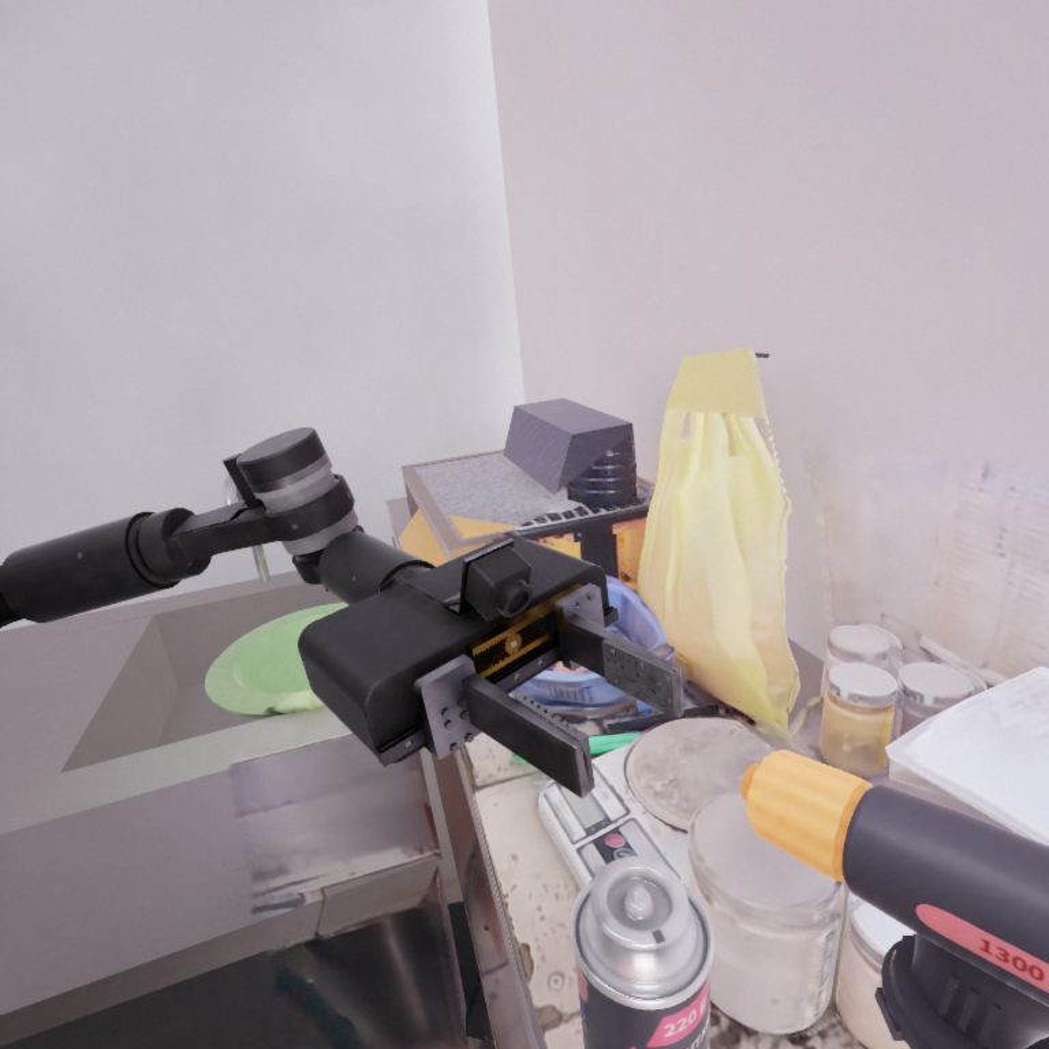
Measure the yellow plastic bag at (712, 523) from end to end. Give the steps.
Real size ≈ 39.4 cm
Edge pixels: (705, 354), (721, 700)
Size in pixels = √((721 − 705)² + (700 − 354)²) = 346 px
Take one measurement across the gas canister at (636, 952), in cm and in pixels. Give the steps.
Real size ≈ 6.1 cm
Edge pixels: (573, 952), (714, 952)
Size in pixels = 714 − 573 = 141 px
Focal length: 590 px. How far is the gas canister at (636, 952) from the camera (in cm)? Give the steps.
Depth = focal length × real size / size in pixels = 590 × 6.1 / 141 = 25.5 cm
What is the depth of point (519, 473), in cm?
105.2
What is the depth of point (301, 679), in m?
0.97
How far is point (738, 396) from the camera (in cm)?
63.8
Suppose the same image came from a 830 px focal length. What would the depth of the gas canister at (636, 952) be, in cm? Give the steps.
Depth = focal length × real size / size in pixels = 830 × 6.1 / 141 = 35.9 cm
